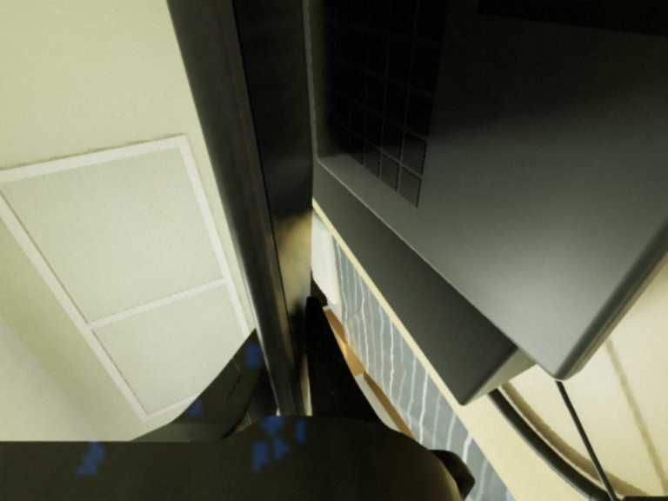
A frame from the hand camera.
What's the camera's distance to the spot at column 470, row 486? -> about 6.4 centimetres
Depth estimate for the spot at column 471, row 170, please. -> about 13.9 centimetres
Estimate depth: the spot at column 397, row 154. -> about 18.1 centimetres
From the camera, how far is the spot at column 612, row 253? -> about 10.0 centimetres
